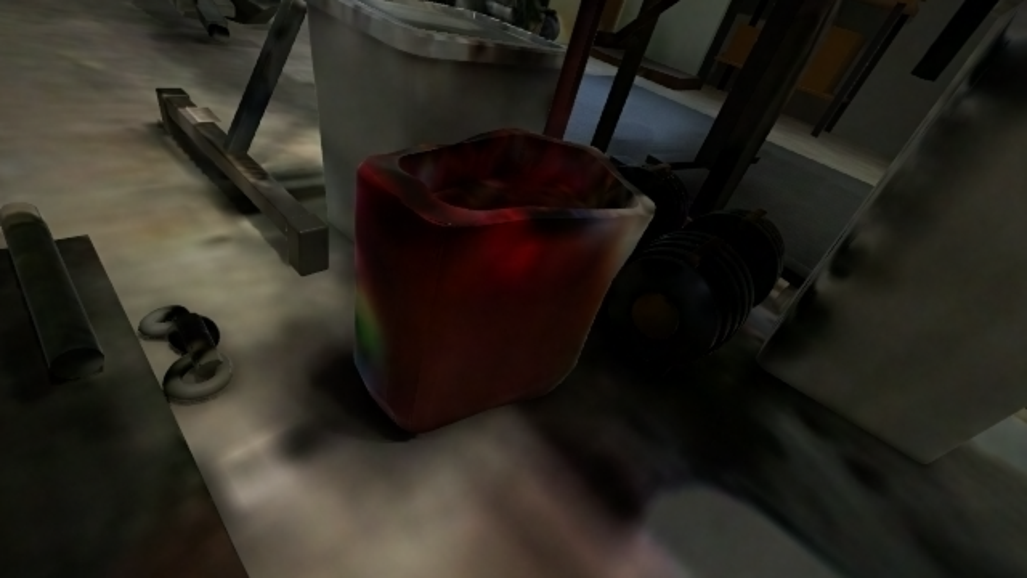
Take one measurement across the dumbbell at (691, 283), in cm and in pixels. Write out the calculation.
Physical size: about 18.7 cm
Edge pixels: (659, 237), (730, 338)
Apparent size = sqrt((730 - 659)^2 + (338 - 237)^2) = 123 px
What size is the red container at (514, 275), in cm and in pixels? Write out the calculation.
Physical size: about 34.7 cm
Edge pixels: (505, 128), (505, 406)
Apparent size = 406 - 128 = 278 px
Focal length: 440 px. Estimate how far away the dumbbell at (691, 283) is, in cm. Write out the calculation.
Distance from the camera = focal length * physical size / apparent size = 440 * 18.7 / 123 = 66.9 cm
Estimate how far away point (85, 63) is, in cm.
110.7
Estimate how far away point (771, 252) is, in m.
0.780
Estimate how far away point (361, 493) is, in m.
0.459
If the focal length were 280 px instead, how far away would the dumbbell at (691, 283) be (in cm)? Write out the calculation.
Distance from the camera = focal length * physical size / apparent size = 280 * 18.7 / 123 = 42.6 cm
